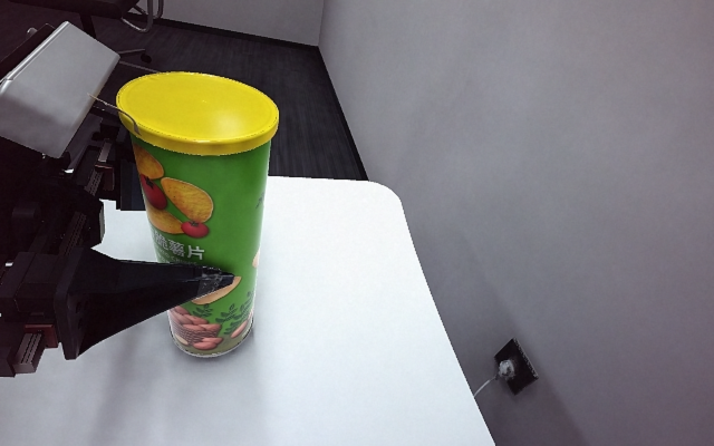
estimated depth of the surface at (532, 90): 68.0 centimeters.
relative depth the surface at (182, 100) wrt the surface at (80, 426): -7.3 centimeters.
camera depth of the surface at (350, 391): 28.9 centimeters.
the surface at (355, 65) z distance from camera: 196.1 centimeters.
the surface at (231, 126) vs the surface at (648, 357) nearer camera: The surface at (231, 126).
